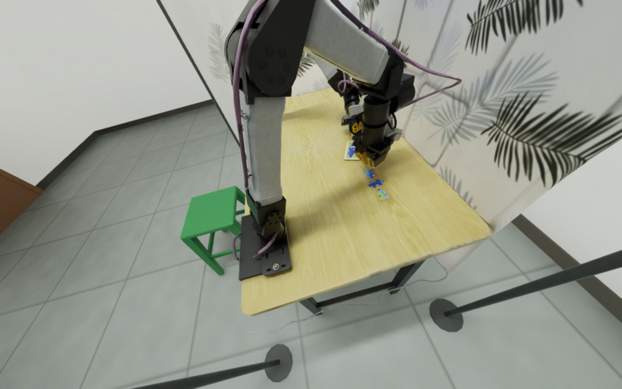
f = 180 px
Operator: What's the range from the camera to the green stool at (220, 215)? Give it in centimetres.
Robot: about 95.9cm
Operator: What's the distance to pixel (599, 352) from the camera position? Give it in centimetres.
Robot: about 74.7cm
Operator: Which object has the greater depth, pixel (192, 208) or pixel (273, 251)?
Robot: pixel (192, 208)
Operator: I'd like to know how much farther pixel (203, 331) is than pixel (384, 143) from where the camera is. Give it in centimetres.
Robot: about 57.3cm
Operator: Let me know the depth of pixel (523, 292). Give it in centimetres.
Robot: about 48.5cm
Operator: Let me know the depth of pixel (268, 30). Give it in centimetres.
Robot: about 19.1cm
